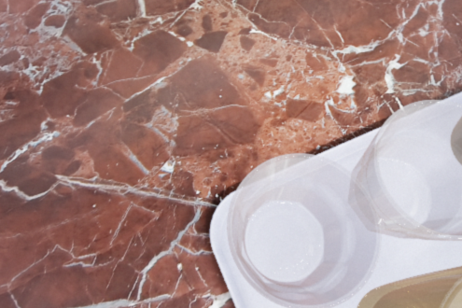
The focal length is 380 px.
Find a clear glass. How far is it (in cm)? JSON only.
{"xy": [310, 229], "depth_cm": 28.7}
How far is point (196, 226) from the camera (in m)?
0.300
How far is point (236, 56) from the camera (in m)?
0.354
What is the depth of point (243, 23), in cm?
36.7
